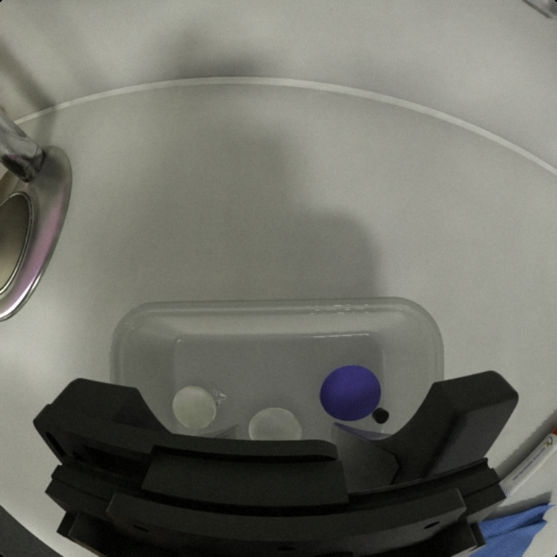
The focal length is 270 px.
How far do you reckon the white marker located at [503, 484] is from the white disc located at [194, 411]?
26.9cm.
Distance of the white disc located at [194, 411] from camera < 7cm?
No.
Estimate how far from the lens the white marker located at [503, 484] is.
12.6cm.
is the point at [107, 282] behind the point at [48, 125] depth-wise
No.
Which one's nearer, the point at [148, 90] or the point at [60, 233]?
The point at [60, 233].
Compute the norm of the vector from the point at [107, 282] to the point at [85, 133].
19.3cm.
